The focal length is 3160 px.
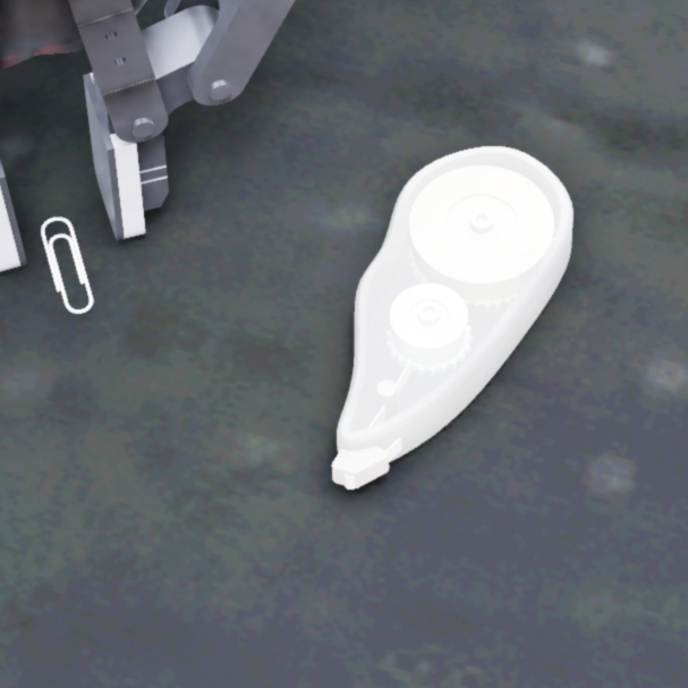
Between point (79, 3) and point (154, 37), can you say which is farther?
point (154, 37)

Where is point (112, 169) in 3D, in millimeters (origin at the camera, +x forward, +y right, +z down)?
(700, -51, -39)

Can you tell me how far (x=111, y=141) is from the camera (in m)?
0.695

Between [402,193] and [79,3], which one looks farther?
[402,193]

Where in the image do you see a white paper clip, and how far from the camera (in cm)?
(73,243), 72.5 cm

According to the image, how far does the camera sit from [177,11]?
0.691 m

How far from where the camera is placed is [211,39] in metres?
0.676

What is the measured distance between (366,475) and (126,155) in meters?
0.089

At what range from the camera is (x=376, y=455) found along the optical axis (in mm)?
680

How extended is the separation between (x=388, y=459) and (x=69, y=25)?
0.379 ft

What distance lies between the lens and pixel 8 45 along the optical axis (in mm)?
655

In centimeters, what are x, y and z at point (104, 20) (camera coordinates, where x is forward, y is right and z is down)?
(64.8, -4.9, -6.6)

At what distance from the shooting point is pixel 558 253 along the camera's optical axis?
2.311 feet

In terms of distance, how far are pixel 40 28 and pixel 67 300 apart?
84mm

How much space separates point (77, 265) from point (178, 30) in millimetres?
65

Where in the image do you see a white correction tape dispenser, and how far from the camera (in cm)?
(474,269), 70.2 cm

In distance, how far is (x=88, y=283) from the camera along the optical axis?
71.9cm

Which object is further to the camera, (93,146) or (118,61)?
(93,146)

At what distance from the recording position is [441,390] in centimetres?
68.4
